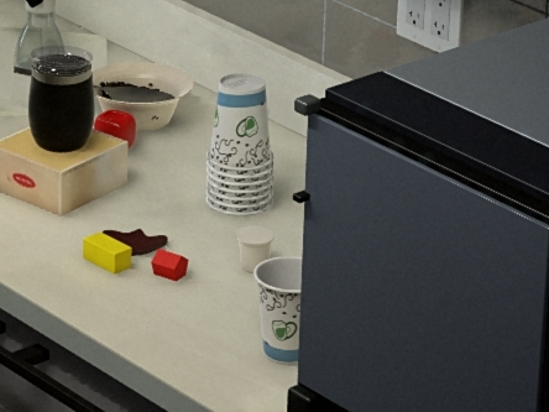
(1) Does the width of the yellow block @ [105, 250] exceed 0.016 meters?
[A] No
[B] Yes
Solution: B
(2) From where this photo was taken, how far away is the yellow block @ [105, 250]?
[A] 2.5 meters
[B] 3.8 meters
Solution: B
